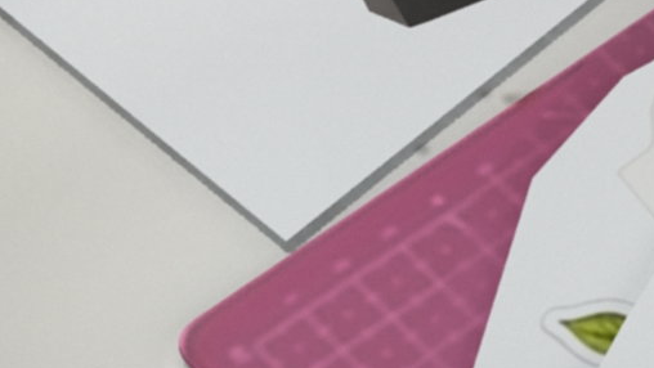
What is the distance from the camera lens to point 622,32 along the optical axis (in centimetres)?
84.3

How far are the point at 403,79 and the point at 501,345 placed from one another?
0.202 ft

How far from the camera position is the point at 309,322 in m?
0.810

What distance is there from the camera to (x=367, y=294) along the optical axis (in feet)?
2.667

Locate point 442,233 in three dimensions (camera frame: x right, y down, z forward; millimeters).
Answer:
(19, 8, 820)

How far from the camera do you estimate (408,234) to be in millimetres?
820

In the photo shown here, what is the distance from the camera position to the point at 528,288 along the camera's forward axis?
0.803 metres

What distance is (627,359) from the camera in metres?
0.791

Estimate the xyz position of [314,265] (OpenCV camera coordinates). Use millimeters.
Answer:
(-2, 13, 817)

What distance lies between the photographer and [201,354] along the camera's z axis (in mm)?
808

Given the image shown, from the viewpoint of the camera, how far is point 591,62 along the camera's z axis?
0.839 metres

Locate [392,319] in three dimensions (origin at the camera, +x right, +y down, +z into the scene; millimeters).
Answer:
(11, 22, 810)

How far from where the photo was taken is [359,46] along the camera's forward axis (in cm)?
84.3
